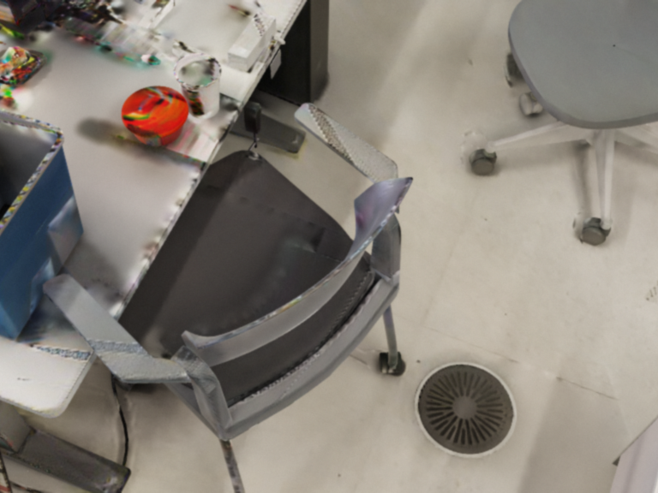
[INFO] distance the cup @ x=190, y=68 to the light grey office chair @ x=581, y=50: 0.97 m
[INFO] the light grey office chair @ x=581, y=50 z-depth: 2.07 m
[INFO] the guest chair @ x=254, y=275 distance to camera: 1.67 m
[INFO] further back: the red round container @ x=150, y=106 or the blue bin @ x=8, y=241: the red round container
